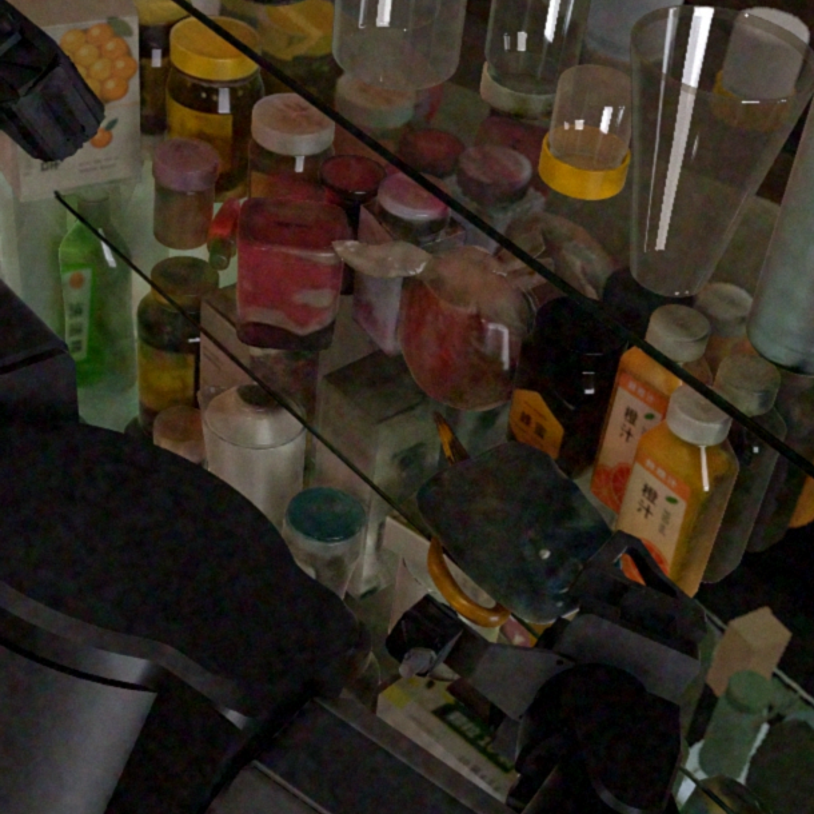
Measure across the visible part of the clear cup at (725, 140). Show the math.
Physical span ≈ 12.5 cm
Endpoints: (725, 8), (725, 246)
Span in the image = 246 − 8 = 238 px
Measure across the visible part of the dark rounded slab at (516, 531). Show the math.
Physical span ≈ 9.9 cm
Endpoints: (467, 573), (574, 484)
Span in the image = √((574 − 467)² + (573 − 484)²) = 139 px
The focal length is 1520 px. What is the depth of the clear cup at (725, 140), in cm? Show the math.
Depth = focal length × physical span ÷ span in the image = 1520 × 12.5 ÷ 238 = 79.8 cm
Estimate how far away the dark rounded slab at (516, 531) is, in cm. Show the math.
Depth = focal length × physical span ÷ span in the image = 1520 × 9.9 ÷ 139 = 108.3 cm
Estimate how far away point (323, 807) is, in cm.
41.3
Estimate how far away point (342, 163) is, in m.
1.18
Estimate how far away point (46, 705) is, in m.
0.41
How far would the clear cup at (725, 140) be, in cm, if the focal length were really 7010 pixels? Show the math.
Depth = focal length × physical span ÷ span in the image = 7010 × 12.5 ÷ 238 = 368.2 cm
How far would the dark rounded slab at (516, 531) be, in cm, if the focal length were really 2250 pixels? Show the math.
Depth = focal length × physical span ÷ span in the image = 2250 × 9.9 ÷ 139 = 160.3 cm
